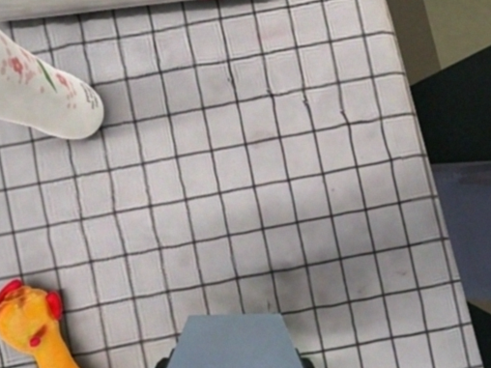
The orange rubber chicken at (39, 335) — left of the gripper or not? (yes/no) yes
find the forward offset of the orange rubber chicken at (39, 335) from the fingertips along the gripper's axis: 98 millimeters
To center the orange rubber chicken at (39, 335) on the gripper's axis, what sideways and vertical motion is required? 193 millimeters left, 29 millimeters down
